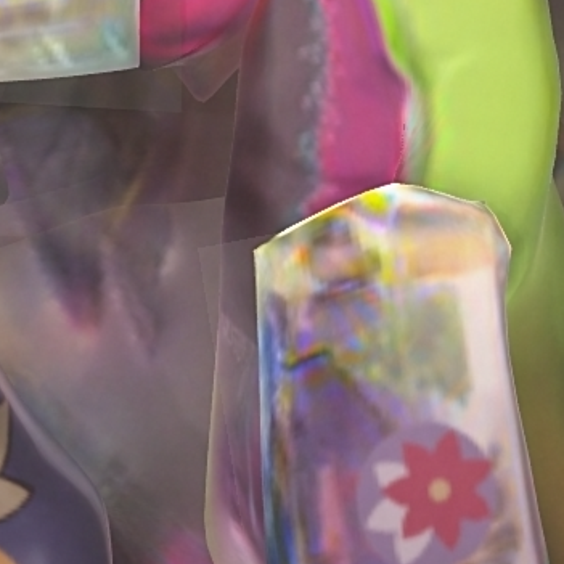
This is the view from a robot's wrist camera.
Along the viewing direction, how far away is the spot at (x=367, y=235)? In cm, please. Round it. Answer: 17 cm
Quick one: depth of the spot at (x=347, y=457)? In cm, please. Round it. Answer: 17 cm
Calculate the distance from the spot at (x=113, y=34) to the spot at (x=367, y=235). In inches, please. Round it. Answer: 2 in
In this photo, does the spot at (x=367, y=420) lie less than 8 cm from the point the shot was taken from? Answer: no
